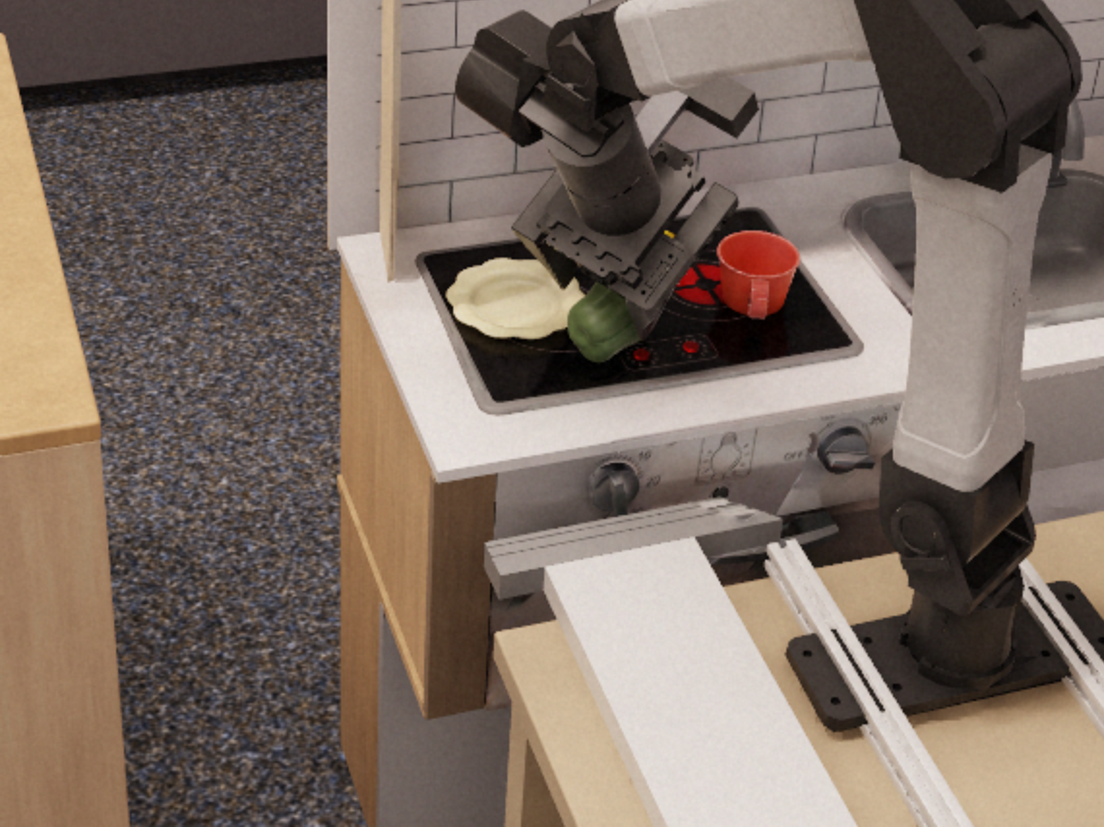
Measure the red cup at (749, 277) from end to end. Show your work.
Physical size ≈ 6.4 cm
Edge pixels: (736, 311), (767, 232)
Size in pixels = √((767 − 736)² + (311 − 232)²) = 85 px
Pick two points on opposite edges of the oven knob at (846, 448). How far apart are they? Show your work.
Physical size ≈ 3.6 cm
Edge pixels: (817, 454), (867, 445)
Size in pixels = √((867 − 817)² + (454 − 445)²) = 51 px
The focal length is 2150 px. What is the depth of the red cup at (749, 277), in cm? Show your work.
Distance from the camera = focal length × physical size / size in pixels = 2150 × 6.4 / 85 = 161.9 cm
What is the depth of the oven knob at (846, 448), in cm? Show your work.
Distance from the camera = focal length × physical size / size in pixels = 2150 × 3.6 / 51 = 151.8 cm
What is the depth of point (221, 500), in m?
2.123
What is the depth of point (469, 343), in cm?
147.4
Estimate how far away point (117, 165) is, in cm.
262.5
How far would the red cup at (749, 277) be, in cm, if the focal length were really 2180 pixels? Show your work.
Distance from the camera = focal length × physical size / size in pixels = 2180 × 6.4 / 85 = 164.1 cm
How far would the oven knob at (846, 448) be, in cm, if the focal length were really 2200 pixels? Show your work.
Distance from the camera = focal length × physical size / size in pixels = 2200 × 3.6 / 51 = 155.3 cm
